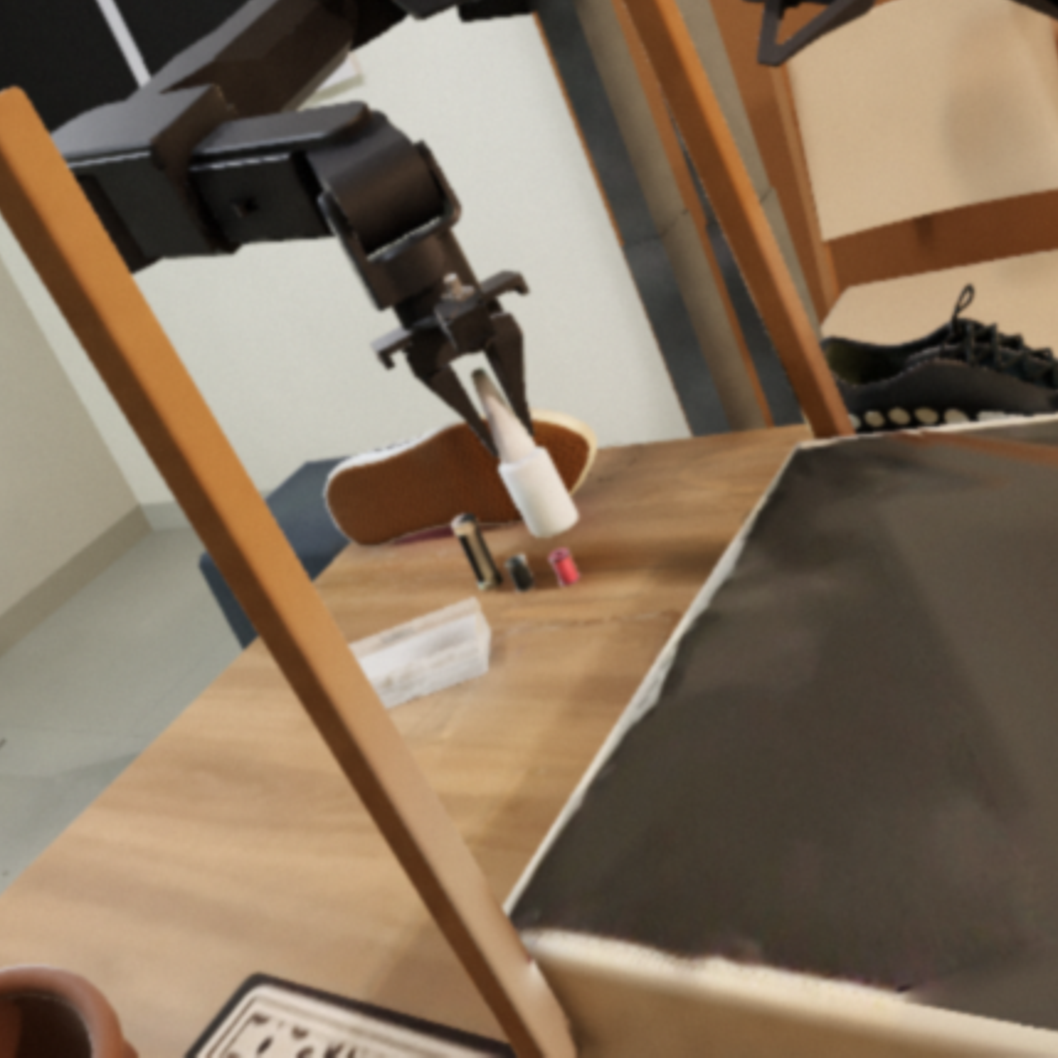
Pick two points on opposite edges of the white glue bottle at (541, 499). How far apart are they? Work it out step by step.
True size ≈ 5.5 cm
Endpoints: (521, 458), (557, 532)
Size in the image = √((557 - 521)² + (532 - 458)²) = 82 px
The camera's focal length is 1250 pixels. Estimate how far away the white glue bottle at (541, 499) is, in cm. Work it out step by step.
Depth = focal length · true size / size in the image = 1250 · 5.5 / 82 = 83.8 cm
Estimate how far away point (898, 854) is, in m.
0.474
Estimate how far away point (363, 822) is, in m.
0.799
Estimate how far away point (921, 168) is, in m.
1.956
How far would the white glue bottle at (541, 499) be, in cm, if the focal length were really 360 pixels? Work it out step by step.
Depth = focal length · true size / size in the image = 360 · 5.5 / 82 = 24.1 cm
